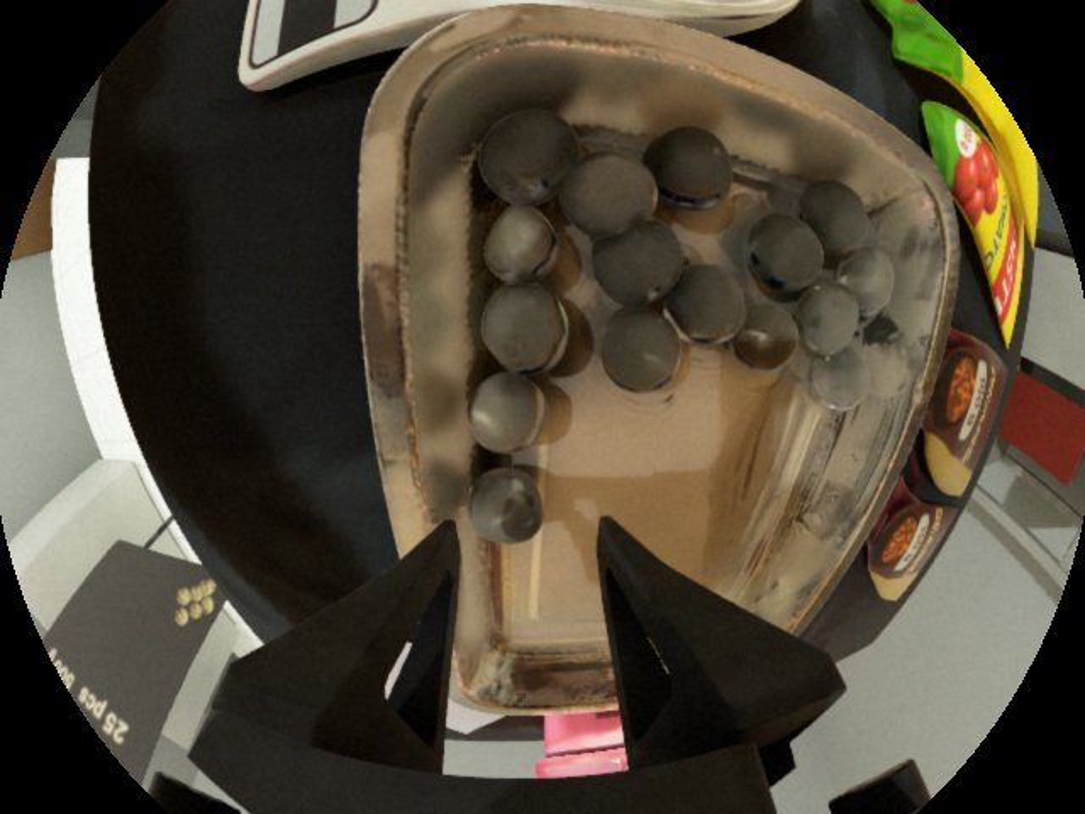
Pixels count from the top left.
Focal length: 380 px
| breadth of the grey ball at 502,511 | 1.1 inches |
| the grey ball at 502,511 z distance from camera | 5.2 inches |
